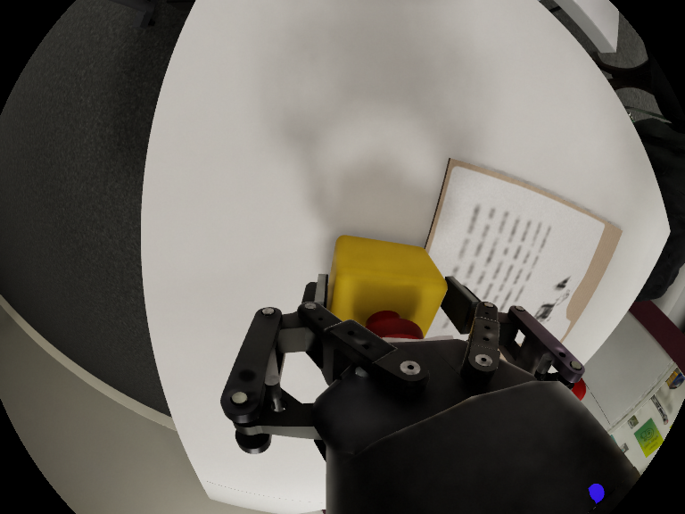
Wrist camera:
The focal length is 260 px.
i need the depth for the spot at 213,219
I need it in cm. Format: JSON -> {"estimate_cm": 17.7}
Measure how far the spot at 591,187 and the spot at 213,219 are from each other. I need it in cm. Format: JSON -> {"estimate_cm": 35.4}
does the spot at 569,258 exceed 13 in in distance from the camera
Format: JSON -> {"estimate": false}
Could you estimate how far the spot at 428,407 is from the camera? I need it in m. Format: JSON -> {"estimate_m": 0.062}
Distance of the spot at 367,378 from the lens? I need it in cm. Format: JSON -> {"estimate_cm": 7.4}
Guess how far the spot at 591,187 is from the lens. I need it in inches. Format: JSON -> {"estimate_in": 6.4}
